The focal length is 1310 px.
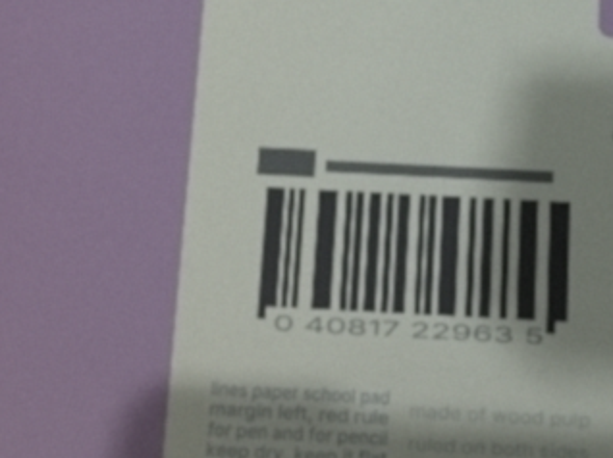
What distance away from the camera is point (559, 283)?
0.14m

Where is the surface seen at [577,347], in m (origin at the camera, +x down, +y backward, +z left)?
(0.013, -0.137, -0.029)

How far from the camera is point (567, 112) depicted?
0.14m

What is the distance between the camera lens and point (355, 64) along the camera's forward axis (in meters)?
0.14

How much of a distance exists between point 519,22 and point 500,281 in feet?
0.10

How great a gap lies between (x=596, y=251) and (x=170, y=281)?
0.151ft

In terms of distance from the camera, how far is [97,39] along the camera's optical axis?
148mm

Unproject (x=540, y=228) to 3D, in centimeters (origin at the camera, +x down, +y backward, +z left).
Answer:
(0.0, -14.0, -2.5)

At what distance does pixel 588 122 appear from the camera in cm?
14.2

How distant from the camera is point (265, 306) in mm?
141

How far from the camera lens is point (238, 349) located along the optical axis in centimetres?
14.0

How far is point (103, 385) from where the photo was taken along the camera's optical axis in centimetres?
14.0

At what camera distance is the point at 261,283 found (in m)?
0.14

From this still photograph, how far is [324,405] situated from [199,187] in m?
0.03

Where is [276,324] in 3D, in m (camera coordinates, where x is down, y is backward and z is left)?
(0.010, -0.140, 0.003)

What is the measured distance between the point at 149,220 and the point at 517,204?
0.131 ft
